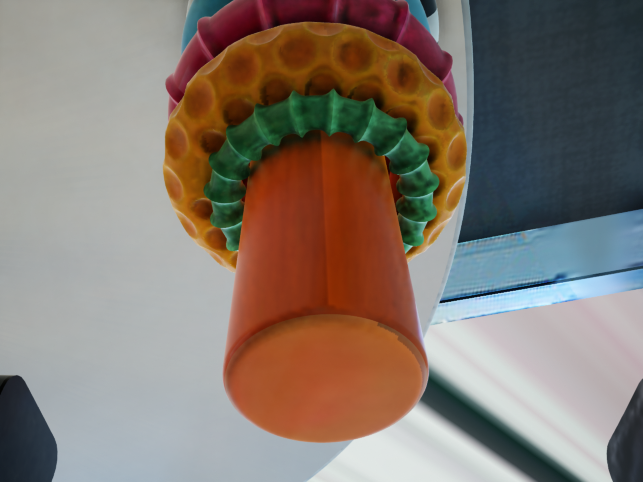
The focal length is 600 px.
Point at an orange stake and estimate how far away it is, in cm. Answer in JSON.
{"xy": [315, 343], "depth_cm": 10.6}
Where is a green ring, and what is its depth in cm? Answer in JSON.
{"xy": [414, 207], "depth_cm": 16.2}
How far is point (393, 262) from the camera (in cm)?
12.2
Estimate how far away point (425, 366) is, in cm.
11.2
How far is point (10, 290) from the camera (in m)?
0.358
